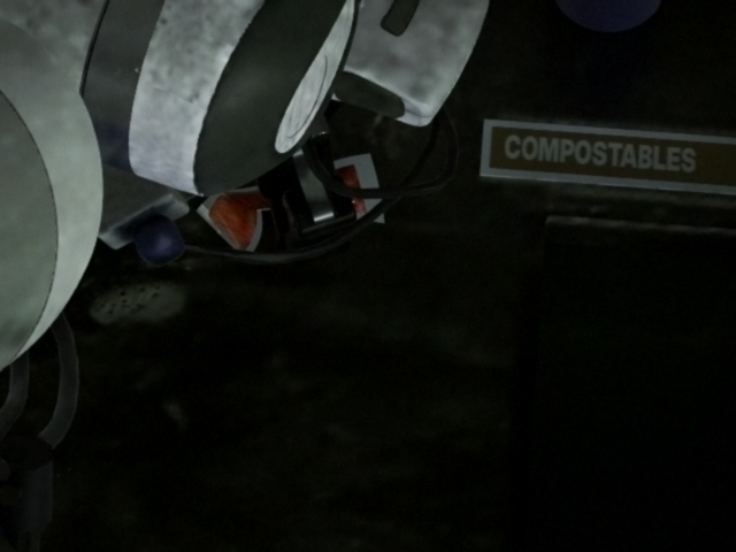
Estimate the camera's range to the point at (549, 59). (Unit: feet) Use a full sentence.
Relative to the camera, the point at (549, 59) sits at a depth of 4.2 feet.

The point at (506, 360) closer than the point at (38, 259)?
No

how far away is the point at (154, 534) from the camera in this shot
(Unit: feet) Use a full sentence.
The camera sees the point at (154, 534) at a depth of 3.8 feet.

What's the length of the vector from the point at (506, 360) to the point at (38, 259)? (Unit: feet) Use a full sentence.
The distance of the point at (506, 360) from the point at (38, 259) is about 1.8 feet.

